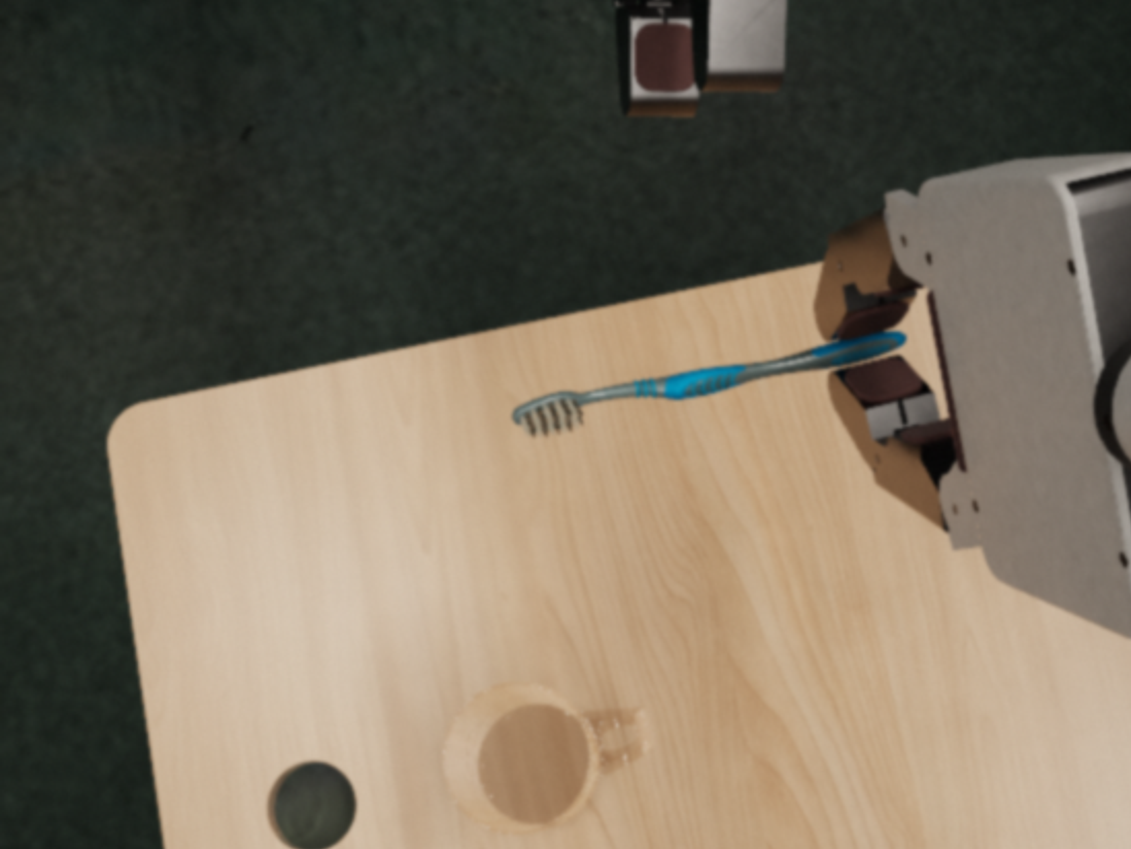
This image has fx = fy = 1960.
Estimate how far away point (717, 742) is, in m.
1.091
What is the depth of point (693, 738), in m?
1.092
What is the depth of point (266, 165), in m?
1.861
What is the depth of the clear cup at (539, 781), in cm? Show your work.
Actual size: about 7.5 cm
Edges: (528, 834), (560, 692)
Size in pixels = sqrt((560 - 528)^2 + (834 - 692)^2) = 146 px
Depth = focal length * actual size / size in pixels = 1960 * 7.5 / 146 = 100.7 cm
